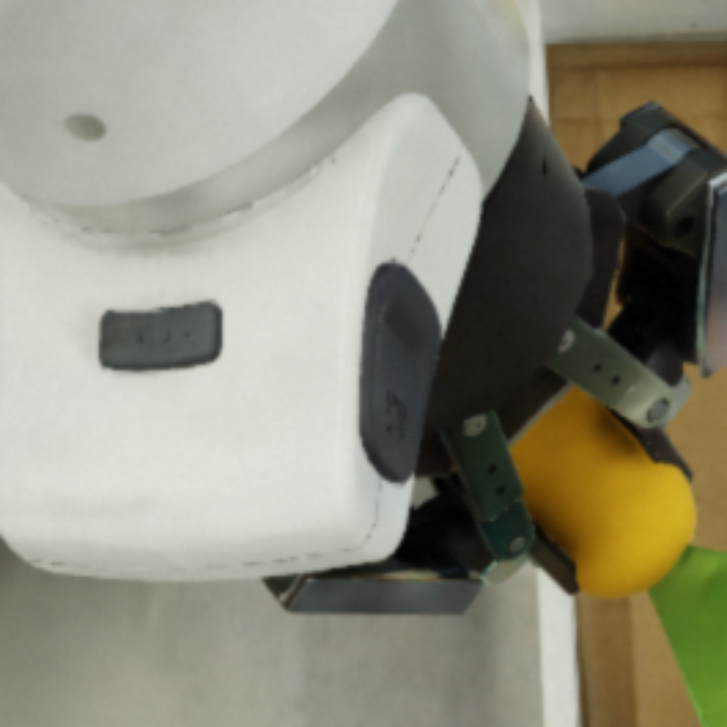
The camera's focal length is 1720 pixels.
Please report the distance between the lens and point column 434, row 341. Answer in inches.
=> Approximately 10.4 inches.
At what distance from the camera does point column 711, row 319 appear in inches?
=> Approximately 15.4 inches.
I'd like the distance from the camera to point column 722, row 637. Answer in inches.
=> Approximately 16.2 inches.
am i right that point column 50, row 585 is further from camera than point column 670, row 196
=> Yes.
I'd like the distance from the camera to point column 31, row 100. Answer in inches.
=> Approximately 9.2 inches.
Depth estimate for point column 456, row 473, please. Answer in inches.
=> Approximately 15.1 inches.
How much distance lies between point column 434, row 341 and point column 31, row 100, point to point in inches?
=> Approximately 2.8 inches.
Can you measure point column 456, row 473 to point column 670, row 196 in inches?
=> Approximately 3.0 inches.
